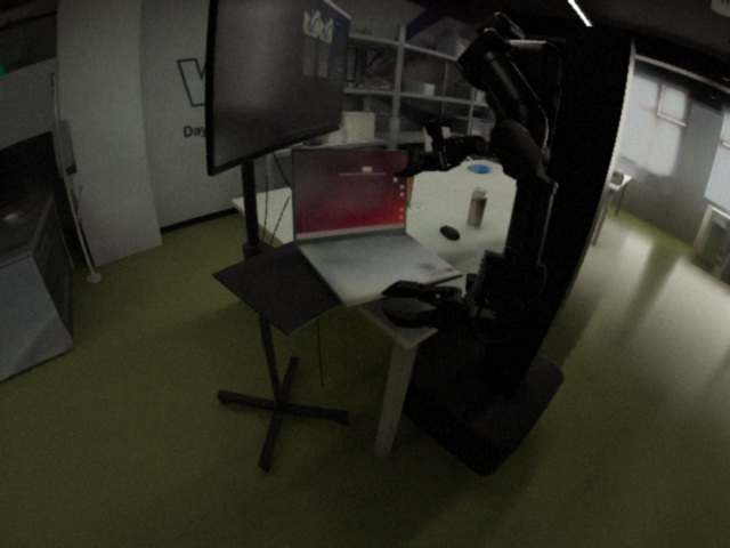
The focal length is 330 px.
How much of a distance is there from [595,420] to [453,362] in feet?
3.19

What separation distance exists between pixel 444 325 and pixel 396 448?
88.3cm

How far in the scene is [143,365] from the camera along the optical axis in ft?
4.85

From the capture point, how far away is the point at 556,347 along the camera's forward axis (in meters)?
1.83

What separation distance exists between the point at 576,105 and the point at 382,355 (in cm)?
146.9

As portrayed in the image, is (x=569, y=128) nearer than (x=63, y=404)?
Yes

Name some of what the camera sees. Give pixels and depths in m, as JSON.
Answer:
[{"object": "laptop computer", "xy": [353, 246], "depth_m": 0.895}, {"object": "whitish cylindrical container", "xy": [480, 200], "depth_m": 1.344}]

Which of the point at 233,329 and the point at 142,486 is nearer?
the point at 142,486

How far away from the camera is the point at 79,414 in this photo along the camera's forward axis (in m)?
1.12

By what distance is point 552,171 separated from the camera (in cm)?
76.7

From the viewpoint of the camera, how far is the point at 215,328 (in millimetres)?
1804

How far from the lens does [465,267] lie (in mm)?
1097

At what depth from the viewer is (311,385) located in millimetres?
1534

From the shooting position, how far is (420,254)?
909 mm

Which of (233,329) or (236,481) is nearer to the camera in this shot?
(236,481)

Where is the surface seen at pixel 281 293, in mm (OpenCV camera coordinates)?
(-182, 43, 701)

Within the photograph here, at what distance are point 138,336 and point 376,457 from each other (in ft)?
5.05

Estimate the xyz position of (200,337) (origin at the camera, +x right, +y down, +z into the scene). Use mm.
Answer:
(-956, 367, 1725)
